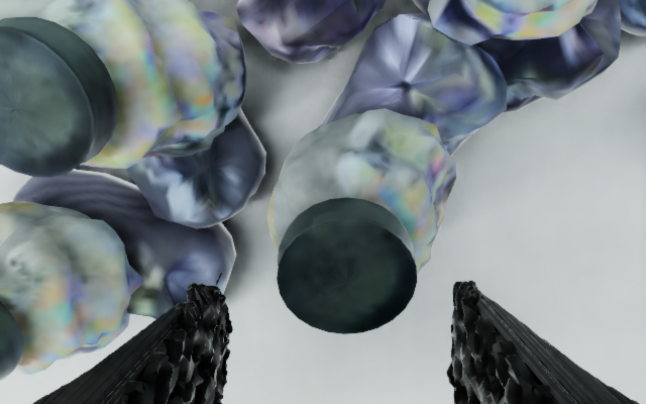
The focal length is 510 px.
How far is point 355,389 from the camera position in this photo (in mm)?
187

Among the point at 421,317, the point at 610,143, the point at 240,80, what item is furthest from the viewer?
the point at 421,317

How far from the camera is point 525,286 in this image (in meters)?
0.17

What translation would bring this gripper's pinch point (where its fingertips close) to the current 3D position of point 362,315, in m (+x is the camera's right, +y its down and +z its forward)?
(0.006, 0.002, 0.007)

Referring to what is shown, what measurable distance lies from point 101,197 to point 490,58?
0.371 ft

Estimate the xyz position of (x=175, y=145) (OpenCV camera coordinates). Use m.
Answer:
(-0.035, -0.013, 0.121)

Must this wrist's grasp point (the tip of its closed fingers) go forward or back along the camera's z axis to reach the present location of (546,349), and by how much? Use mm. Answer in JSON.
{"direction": "back", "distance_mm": 31}

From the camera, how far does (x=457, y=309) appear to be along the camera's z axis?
0.296 ft

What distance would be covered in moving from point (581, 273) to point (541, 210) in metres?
0.03

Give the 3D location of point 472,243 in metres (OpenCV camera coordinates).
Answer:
(0.049, 0.014, 0.167)

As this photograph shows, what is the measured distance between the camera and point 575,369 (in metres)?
0.06

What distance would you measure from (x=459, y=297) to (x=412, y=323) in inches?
3.63

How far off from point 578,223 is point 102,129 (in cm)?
14.2

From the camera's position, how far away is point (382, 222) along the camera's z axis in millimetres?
98

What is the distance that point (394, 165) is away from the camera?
0.11 meters

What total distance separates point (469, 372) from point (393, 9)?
103 millimetres

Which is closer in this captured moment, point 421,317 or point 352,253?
point 352,253

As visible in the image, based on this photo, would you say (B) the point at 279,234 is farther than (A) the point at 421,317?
No

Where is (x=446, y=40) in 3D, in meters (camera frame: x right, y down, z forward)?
(0.029, -0.038, 0.122)

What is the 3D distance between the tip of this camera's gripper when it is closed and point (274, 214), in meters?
0.03

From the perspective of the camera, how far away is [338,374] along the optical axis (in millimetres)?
185

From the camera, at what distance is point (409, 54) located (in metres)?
0.12

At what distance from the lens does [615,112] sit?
15.2 centimetres

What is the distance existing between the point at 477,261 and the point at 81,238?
119 mm

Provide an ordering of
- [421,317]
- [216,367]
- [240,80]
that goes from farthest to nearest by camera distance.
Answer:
[421,317]
[240,80]
[216,367]

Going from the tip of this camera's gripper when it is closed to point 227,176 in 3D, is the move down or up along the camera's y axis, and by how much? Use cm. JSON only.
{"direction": "up", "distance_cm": 2.8}
